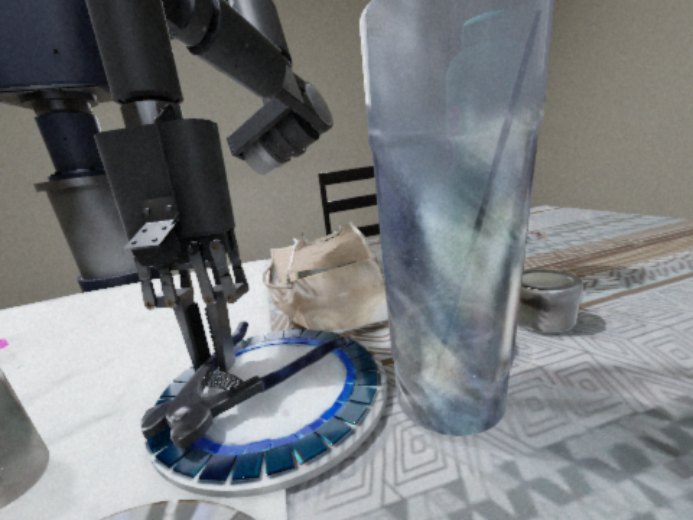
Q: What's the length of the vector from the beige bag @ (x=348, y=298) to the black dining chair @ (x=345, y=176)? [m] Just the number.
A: 1.006
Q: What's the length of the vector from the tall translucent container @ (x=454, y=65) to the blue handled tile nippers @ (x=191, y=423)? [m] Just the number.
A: 0.259
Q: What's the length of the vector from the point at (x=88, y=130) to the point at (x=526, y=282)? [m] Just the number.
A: 0.805
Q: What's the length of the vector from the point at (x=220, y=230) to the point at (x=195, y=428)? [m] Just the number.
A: 0.146
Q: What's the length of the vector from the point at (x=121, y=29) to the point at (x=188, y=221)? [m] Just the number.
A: 0.126
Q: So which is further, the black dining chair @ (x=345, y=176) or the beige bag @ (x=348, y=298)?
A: black dining chair
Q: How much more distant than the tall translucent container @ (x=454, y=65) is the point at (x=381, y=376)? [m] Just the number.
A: 0.127
